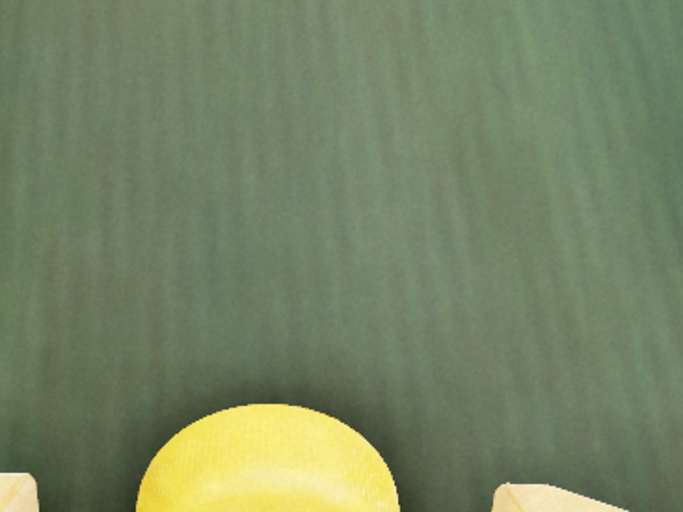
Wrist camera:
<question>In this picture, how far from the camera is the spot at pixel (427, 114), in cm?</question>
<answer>14.2cm from the camera.</answer>
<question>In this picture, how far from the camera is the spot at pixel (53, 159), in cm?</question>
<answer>13.5cm from the camera.</answer>
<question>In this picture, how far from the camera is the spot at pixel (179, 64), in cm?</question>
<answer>14.2cm from the camera.</answer>
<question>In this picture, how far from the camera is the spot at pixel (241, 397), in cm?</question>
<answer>12.5cm from the camera.</answer>
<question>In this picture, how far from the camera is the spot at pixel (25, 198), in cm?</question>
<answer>13.3cm from the camera.</answer>
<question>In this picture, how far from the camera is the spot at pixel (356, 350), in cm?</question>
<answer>12.9cm from the camera.</answer>
